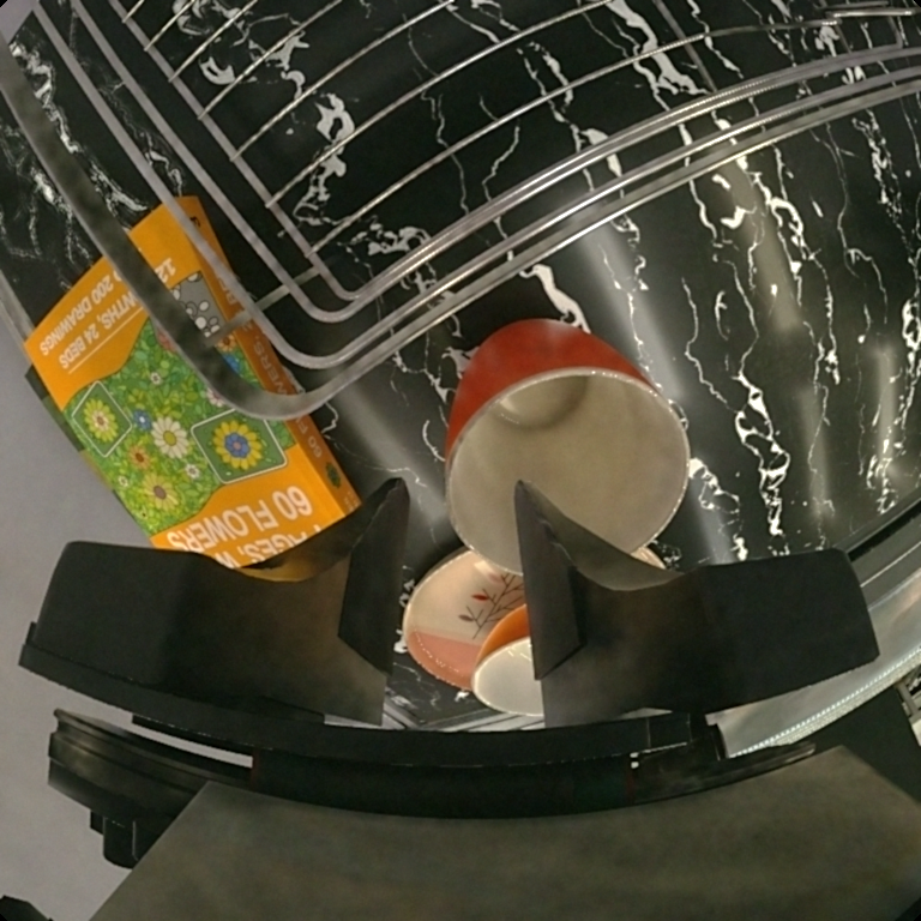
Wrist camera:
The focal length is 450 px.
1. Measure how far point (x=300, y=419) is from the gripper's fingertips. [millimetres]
Point (x=300, y=419) lies roughly 89mm from the fingertips.
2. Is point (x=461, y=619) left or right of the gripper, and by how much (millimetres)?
Measured sideways from the fingers, the position of point (x=461, y=619) is 1mm to the right.
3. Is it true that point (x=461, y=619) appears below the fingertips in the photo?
Yes.
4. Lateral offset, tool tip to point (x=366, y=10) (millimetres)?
The off-center distance of point (x=366, y=10) from the gripper centerline is 44mm to the left.
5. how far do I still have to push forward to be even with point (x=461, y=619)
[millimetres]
Counting only the direction the gripper points, point (x=461, y=619) is ahead of the jaw tips by 14mm.
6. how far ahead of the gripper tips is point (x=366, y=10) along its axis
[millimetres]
The forward offset of point (x=366, y=10) from the gripper's fingertips along the tool axis is 161mm.
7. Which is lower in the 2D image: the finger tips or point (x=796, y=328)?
In the 2D image, the finger tips appear lower than point (x=796, y=328).
